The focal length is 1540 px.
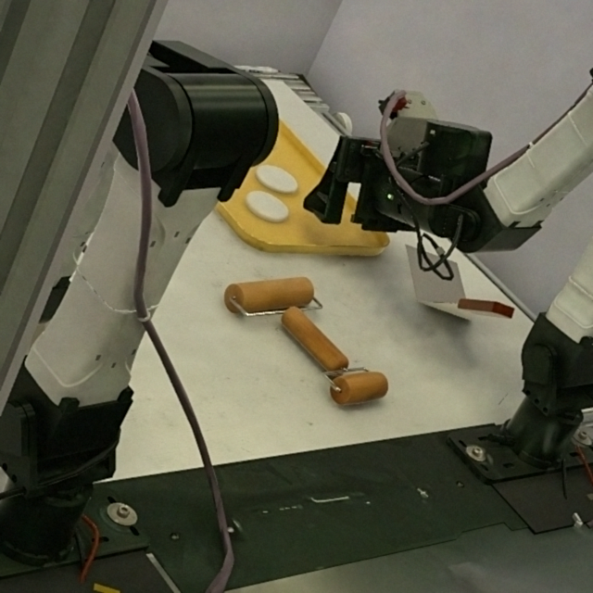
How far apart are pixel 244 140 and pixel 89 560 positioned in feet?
1.21

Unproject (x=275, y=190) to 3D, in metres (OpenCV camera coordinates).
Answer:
(-0.025, -0.128, 1.858)

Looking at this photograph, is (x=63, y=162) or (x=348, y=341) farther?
(x=348, y=341)

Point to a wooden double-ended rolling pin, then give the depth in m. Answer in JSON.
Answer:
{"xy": [331, 359], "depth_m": 1.557}

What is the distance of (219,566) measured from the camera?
1.25m

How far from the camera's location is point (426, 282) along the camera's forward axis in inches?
72.33

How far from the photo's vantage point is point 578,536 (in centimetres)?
151.1

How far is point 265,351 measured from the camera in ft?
5.11

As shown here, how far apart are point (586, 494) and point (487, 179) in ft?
1.11

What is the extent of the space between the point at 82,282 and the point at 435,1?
113.0 centimetres

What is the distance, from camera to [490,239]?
157.5 cm

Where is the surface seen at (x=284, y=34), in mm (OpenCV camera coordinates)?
(-16, -370, 2175)

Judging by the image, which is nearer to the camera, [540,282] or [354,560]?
[354,560]

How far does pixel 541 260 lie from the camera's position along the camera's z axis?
1.96m

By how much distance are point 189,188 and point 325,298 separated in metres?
0.71

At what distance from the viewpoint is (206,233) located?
67.33 inches

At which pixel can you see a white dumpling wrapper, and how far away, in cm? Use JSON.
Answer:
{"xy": [271, 180], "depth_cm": 186.6}

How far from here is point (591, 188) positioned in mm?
1903

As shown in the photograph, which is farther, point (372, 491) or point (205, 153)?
point (372, 491)
